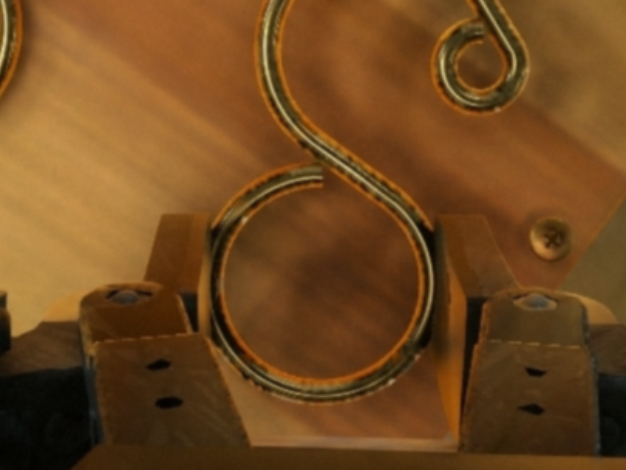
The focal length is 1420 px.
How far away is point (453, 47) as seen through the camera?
0.20m

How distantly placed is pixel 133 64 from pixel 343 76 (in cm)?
3.2

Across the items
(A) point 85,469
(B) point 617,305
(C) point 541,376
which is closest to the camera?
(A) point 85,469

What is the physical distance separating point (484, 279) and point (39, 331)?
0.180 ft

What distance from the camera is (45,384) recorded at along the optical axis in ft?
0.51

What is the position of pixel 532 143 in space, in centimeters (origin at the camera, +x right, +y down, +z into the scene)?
(3.4, -1.4, 21.8)

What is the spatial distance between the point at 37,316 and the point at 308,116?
52 millimetres

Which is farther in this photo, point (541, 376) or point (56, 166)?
point (56, 166)

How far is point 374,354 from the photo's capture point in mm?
222

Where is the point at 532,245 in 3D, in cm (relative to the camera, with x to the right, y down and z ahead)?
(3.4, 0.2, 21.9)

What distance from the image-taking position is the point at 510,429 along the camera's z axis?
0.399 ft

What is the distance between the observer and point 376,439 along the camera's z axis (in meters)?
0.14

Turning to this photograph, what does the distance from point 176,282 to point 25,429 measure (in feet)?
0.09

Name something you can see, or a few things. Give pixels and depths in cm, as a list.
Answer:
- gold hook (271, 65): 20.2 cm

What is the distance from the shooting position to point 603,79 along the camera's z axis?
0.709ft

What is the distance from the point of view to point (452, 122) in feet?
0.71

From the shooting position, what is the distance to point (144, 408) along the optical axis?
12.3 cm

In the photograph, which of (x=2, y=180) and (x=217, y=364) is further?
(x=2, y=180)
